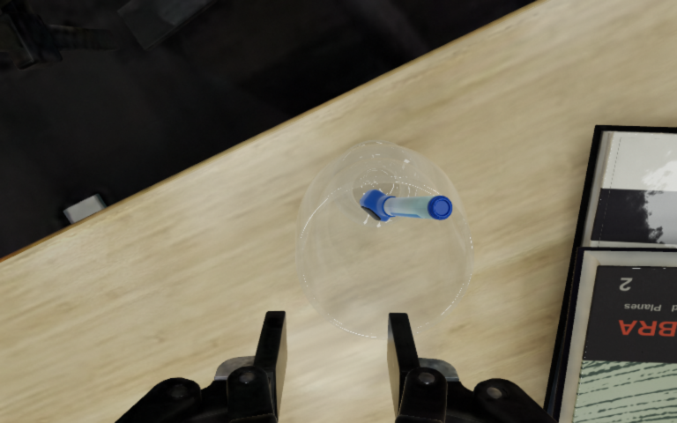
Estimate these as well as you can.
Q1. how far r the fingers from the marker located at (442, 209)
Measure in mm. Digits only.
A1. 62

Q2. How big a vertical shift, in the end effector's frame, aims the gripper at the spot at (291, 124)? Measure in mm.
A2. up: 50

Q3. how far sideways is the spot at (291, 124) from the tool tip
Measure in mm.
A3. left: 31

